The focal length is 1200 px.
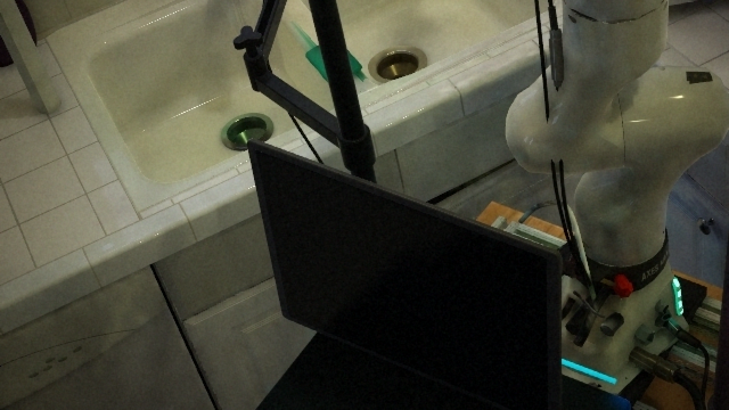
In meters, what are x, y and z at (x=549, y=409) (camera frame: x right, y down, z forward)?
(0.194, 0.214, 1.259)

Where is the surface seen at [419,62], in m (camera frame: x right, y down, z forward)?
(0.105, -0.272, 2.292)

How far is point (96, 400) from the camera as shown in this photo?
193.9cm

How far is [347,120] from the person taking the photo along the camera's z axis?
135.2 centimetres

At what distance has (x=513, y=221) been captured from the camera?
179.3cm

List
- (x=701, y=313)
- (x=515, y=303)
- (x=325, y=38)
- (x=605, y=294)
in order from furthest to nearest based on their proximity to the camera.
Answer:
(x=701, y=313)
(x=605, y=294)
(x=325, y=38)
(x=515, y=303)

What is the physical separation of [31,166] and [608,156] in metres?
1.011

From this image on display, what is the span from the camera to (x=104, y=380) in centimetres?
192.2

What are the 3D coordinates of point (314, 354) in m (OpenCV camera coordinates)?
(-0.058, 0.176, 1.414)

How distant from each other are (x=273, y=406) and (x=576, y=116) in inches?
18.53

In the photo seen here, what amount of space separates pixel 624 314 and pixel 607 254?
0.084 m

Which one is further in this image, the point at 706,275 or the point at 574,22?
the point at 706,275

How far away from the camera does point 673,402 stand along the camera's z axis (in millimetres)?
1567

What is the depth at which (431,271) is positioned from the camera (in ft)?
4.052

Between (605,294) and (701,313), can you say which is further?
(701,313)

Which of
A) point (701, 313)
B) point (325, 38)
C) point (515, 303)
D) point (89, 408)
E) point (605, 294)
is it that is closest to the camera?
point (515, 303)

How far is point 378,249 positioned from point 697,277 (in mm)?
1019

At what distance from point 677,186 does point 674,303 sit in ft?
1.602

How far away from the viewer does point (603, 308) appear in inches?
59.53

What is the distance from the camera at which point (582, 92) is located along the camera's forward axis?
1.301 metres

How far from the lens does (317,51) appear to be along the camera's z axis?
6.714 feet

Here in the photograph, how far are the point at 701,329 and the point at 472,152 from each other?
53.6 centimetres

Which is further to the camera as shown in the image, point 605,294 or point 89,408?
point 89,408
